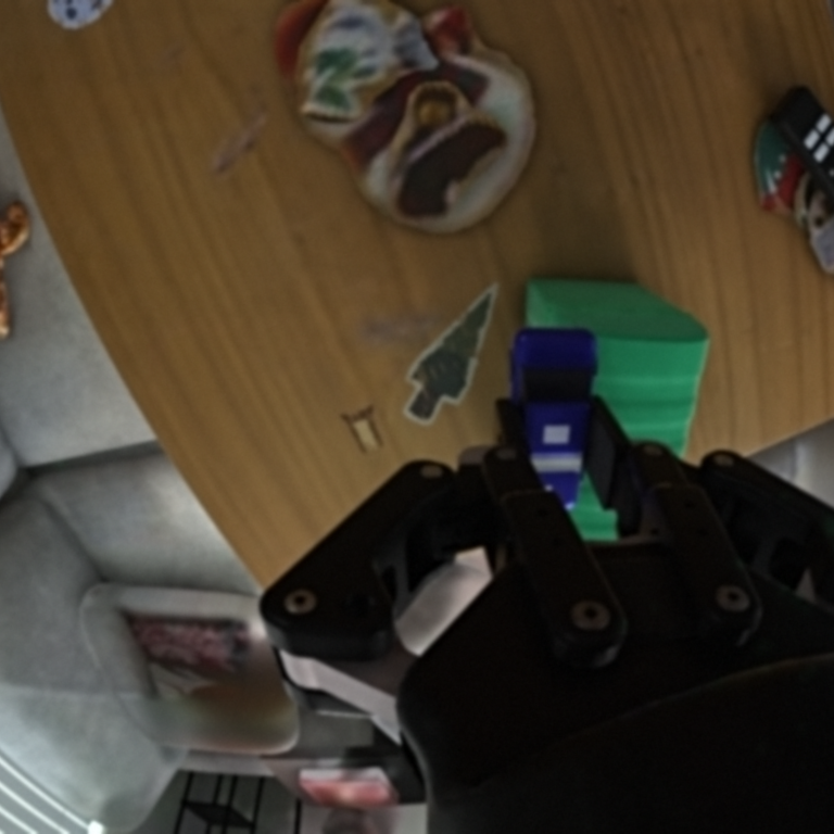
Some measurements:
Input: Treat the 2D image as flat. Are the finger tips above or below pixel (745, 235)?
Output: below
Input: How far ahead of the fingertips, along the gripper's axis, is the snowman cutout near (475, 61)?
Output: 119 millimetres
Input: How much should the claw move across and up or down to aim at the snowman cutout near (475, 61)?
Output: 17 millimetres left / 139 millimetres up
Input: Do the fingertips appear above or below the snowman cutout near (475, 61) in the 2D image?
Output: below
